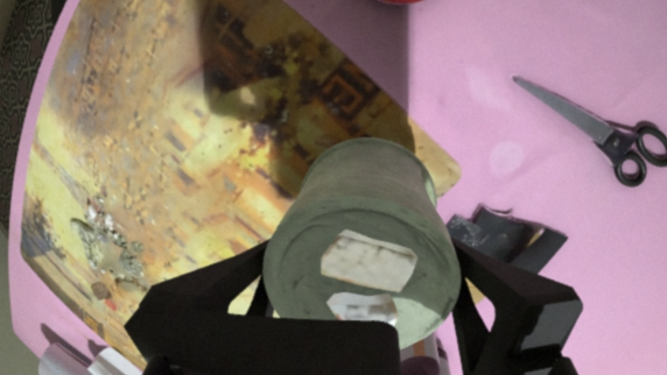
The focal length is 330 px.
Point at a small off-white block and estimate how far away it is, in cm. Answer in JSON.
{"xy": [357, 262], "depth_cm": 11.7}
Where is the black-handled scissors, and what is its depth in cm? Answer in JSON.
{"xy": [616, 139], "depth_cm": 20.2}
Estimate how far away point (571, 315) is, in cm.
7.7
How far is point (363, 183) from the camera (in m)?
0.119
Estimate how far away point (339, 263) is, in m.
0.118
